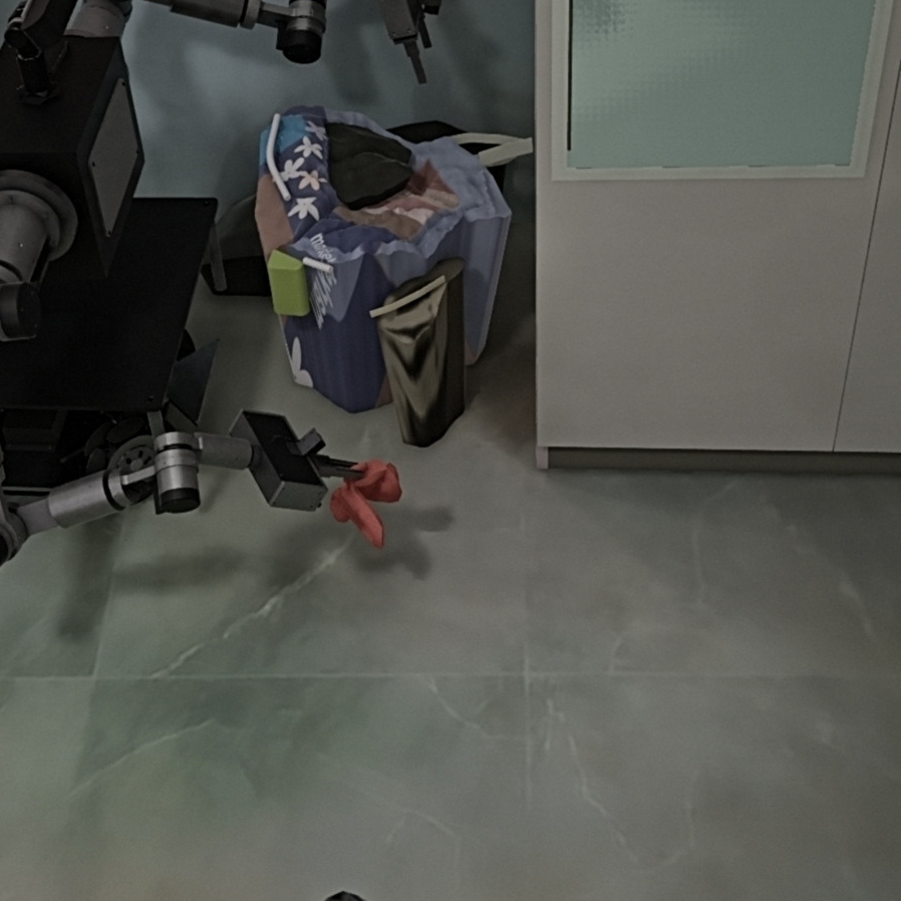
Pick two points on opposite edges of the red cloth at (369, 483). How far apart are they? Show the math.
Actual span ≈ 10.3 cm
Endpoints: (355, 524), (379, 459)
Apparent span = √((379 − 355)² + (524 − 459)²) = 69 px
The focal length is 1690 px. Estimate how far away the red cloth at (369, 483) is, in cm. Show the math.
Distance = focal length × actual span ÷ apparent span = 1690 × 10.3 ÷ 69 = 252.3 cm
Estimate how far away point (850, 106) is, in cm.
216.0
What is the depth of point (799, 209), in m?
2.29
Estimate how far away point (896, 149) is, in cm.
219.9
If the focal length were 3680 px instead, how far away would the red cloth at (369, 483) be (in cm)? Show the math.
Distance = focal length × actual span ÷ apparent span = 3680 × 10.3 ÷ 69 = 549.3 cm
